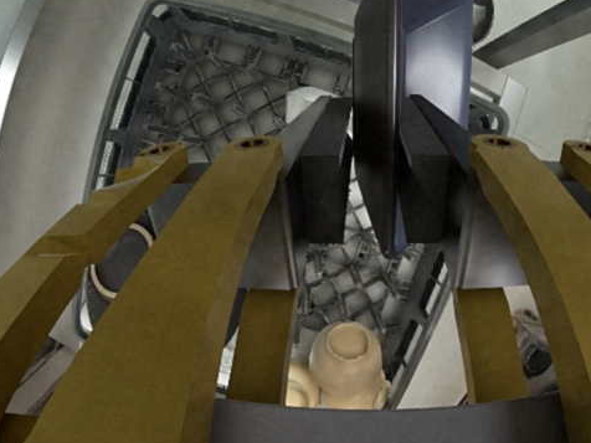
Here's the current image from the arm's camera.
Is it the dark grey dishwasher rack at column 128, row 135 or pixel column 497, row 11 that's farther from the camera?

Pixel column 497, row 11.

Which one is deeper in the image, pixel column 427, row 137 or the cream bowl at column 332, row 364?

The cream bowl at column 332, row 364.

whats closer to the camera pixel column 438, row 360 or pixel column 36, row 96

Pixel column 36, row 96.

